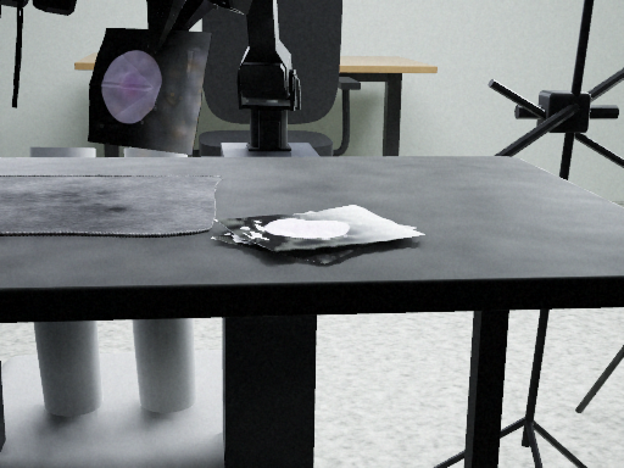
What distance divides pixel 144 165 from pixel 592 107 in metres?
0.745

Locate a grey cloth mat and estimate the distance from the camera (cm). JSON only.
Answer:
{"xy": [89, 211], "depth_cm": 96.2}

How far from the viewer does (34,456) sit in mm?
1503

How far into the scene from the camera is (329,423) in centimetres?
220.2

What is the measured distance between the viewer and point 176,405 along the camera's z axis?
166.5 cm

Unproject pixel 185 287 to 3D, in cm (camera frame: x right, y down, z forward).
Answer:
(-9.8, 4.1, 72.9)

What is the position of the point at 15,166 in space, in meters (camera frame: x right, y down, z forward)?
(-0.391, -0.089, 1.231)

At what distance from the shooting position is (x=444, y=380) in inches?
97.08

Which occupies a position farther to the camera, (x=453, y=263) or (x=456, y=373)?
(x=456, y=373)

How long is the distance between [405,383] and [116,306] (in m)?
1.797

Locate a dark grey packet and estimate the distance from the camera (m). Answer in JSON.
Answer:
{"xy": [126, 81], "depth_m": 1.004}

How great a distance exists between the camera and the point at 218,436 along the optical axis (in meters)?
1.582

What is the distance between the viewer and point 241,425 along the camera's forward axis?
57.20 inches

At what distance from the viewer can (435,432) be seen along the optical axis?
216.9 cm

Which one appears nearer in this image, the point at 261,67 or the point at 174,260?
the point at 174,260

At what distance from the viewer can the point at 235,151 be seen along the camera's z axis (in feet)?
4.589

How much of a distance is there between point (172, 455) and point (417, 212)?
730 millimetres

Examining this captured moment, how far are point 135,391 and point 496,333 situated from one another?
760 mm

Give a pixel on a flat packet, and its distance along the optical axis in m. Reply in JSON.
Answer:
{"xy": [317, 235], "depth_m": 0.854}

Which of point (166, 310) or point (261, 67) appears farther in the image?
point (261, 67)
